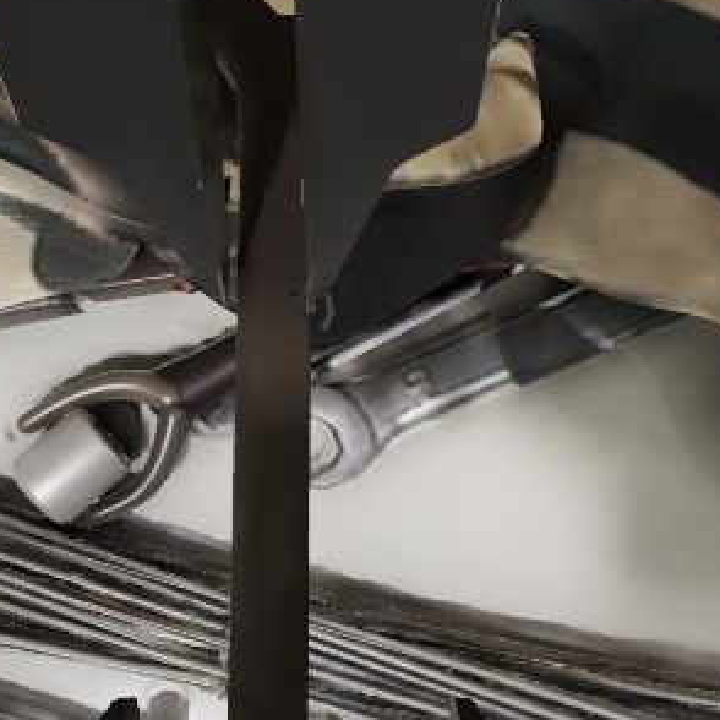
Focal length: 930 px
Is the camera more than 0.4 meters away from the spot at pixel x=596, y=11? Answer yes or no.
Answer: No
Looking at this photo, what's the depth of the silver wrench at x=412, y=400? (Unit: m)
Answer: 0.204 meters from the camera.
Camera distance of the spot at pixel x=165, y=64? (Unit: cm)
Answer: I'd say 6.2 centimeters.
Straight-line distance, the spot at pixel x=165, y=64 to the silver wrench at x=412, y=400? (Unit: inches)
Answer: ~5.8 inches
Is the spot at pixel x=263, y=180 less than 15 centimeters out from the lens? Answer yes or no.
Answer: Yes
